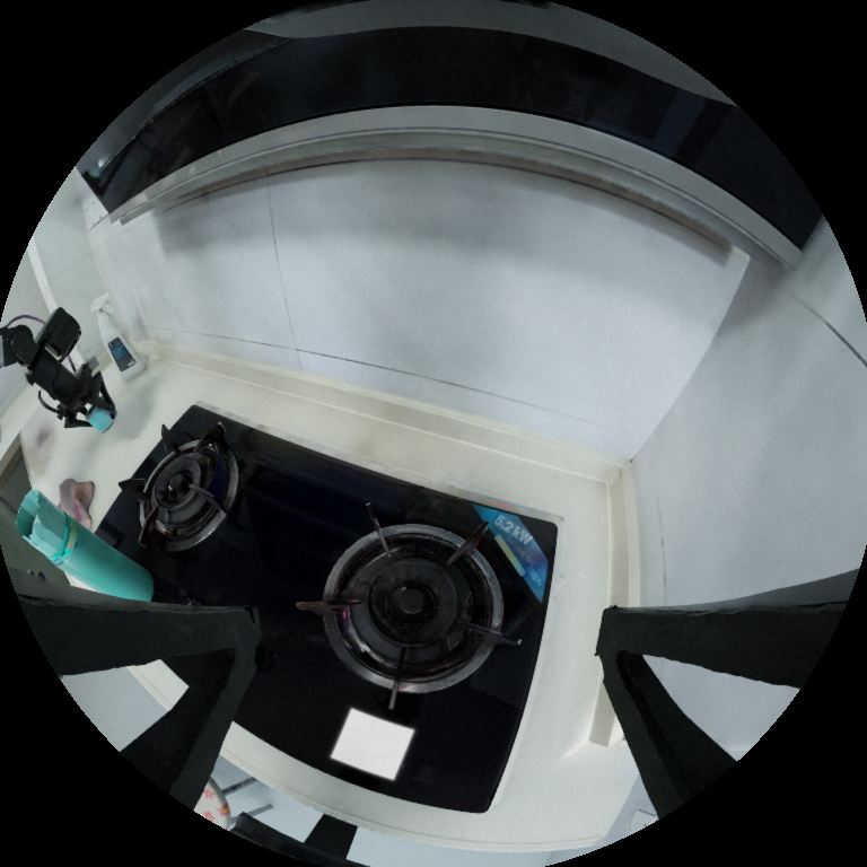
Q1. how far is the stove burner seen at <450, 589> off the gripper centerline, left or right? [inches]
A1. Right: 0.9 in

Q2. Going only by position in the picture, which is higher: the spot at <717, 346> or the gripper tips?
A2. The spot at <717, 346>

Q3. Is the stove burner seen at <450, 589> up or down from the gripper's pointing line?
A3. Down

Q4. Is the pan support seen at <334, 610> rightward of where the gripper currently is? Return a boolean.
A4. False

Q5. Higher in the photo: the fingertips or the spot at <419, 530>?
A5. The spot at <419, 530>

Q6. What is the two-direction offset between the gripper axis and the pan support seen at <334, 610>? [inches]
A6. Left: 4.2 in; down: 5.1 in

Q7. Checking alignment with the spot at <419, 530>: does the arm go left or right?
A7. Left

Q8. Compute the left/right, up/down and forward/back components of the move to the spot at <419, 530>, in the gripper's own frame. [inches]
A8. Left: 0.6 in; down: 2.2 in; forward: 13.0 in

